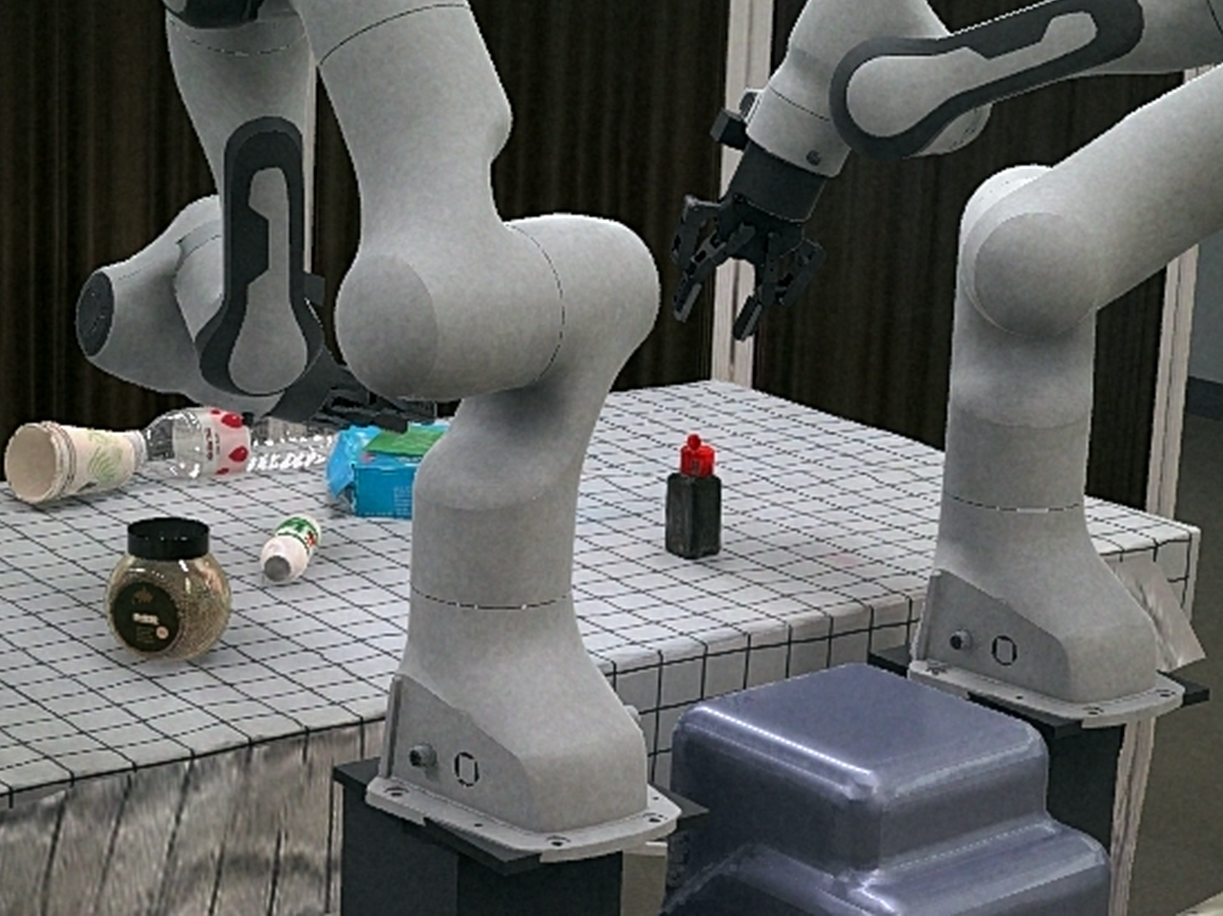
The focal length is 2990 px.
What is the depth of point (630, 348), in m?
2.024
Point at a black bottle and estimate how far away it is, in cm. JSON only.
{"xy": [699, 518], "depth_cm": 260.0}
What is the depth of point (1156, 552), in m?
2.758
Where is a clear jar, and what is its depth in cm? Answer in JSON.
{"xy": [153, 617], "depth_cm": 225.8}
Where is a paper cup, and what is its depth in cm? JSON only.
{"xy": [39, 460], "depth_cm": 271.2}
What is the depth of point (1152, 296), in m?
3.372
